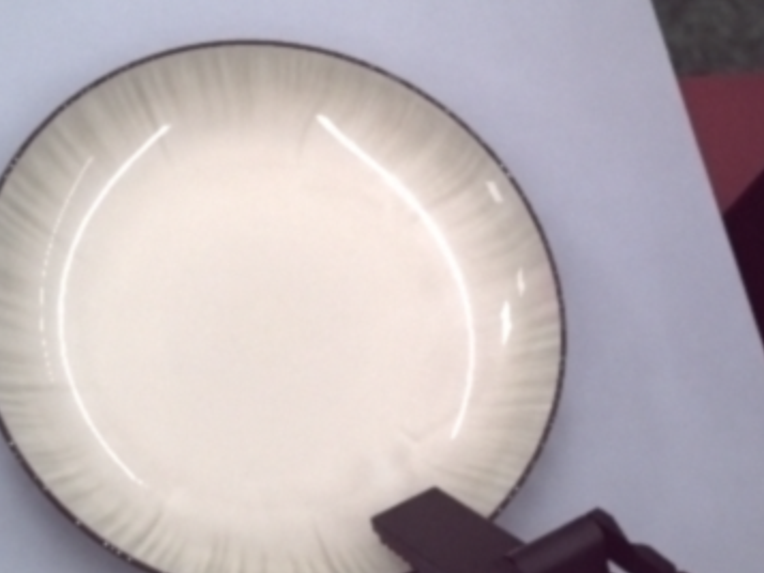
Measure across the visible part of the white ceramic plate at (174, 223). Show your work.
Actual span ≈ 18.3 cm
Edge pixels: (34, 485), (496, 155)
Span in the image = √((496 − 34)² + (485 − 155)²) = 568 px
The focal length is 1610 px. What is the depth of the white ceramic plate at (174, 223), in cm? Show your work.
Distance from the camera = focal length × actual span / span in the image = 1610 × 18.3 / 568 = 51.9 cm
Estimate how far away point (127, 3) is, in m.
0.559
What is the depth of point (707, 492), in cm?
52.7
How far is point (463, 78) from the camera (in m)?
0.578
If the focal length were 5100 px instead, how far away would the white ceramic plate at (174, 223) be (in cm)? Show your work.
Distance from the camera = focal length × actual span / span in the image = 5100 × 18.3 / 568 = 164.3 cm
